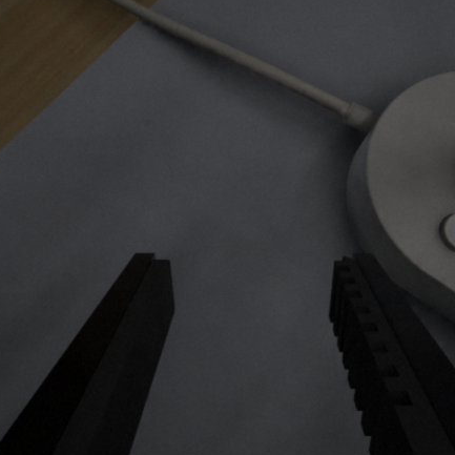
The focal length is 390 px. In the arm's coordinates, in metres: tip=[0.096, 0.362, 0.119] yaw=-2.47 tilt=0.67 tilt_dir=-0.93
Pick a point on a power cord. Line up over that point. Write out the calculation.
Power cord: pixel (129, 4)
Where the gripper would land: (249, 312)
Gap right in the picture ≈ -0.061 m
Gap up in the picture ≈ 0.156 m
Picture right, in the arm's axes = (cos(yaw), sin(yaw)) = (cos(-2.47), sin(-2.47)) = (-0.783, -0.622)
Picture up, in the arm's axes = (-sin(yaw), cos(yaw)) = (0.622, -0.783)
Move = gap right × picture right + gap up × picture up = -0.061 × (-0.783, -0.622) + 0.156 × (0.622, -0.783) = (0.145, -0.084) m
New position = tip + move = (0.096, 0.362) + (0.145, -0.084) = (0.241, 0.278) m
Distance to move = √(0.145² + (-0.084)²) = 0.168 m
Lined up before moving (within 0.02 m)? 0.168 ≥ 0.02, so no
